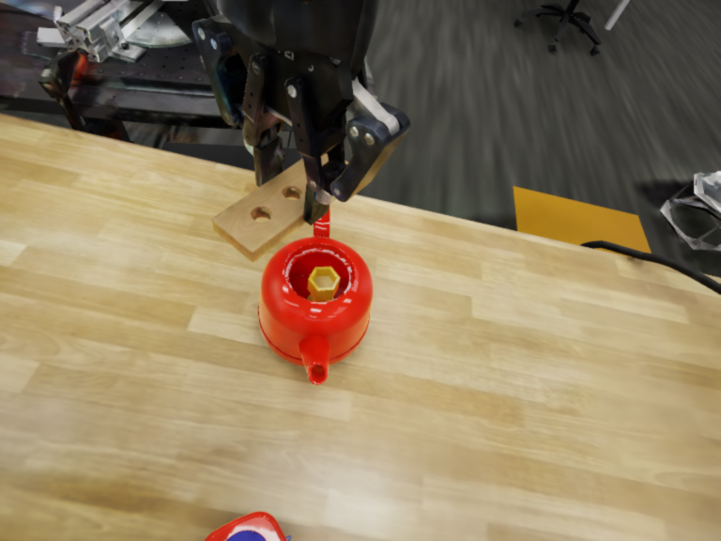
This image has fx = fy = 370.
Q1. Check which of the black cable near (693, 274) and the red teapot near (304, 345) is farther from the camera.
A1. the black cable

Q2. So how far away from us is the brown flat block near (289, 182) in this picture, in inches?
A2. 11.1 in

Q3. Distance from the black cable near (693, 274) to the brown flat block near (289, 182), in inches?
A3. 19.7 in

Q4. So how far away from us is the spot at (682, 457) in this picture, in inches?
A4. 14.4 in

Q5. Give the depth of the spot at (320, 93) relative to the camera. [inches]
A5. 7.5 in

